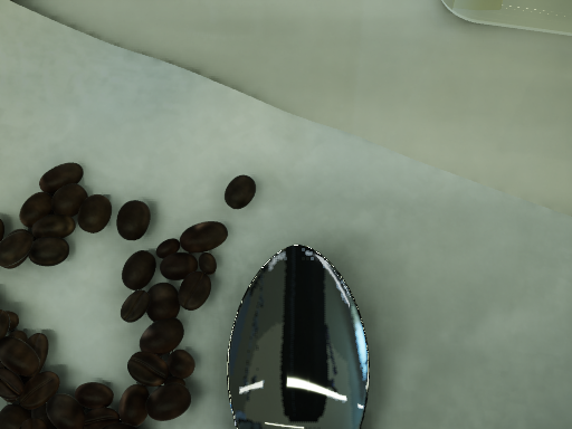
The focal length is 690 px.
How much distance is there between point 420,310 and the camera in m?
0.184

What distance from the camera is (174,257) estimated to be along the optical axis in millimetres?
183

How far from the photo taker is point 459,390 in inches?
6.95

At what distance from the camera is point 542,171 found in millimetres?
201

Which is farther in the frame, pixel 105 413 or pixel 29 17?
pixel 29 17

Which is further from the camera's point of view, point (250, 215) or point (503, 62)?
point (503, 62)

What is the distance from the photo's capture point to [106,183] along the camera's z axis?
19.2cm

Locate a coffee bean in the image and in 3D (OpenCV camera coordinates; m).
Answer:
(240, 184), at (-0.012, -0.008, 0.189)

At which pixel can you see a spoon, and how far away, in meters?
[275,334], 0.170 meters

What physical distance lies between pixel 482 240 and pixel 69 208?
11.3 centimetres

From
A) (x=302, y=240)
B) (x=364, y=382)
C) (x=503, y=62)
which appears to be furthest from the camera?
(x=503, y=62)

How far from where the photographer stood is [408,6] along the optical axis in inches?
8.70

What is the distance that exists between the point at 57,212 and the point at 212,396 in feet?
0.211

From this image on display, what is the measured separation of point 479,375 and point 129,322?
0.091m

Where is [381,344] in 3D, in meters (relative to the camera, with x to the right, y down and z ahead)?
(0.025, 0.034, 0.180)

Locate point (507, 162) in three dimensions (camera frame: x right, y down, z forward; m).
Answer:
(0.065, -0.015, 0.202)

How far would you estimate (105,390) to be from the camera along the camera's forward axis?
0.560ft

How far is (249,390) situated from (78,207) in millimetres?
68

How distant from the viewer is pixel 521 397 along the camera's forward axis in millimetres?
176
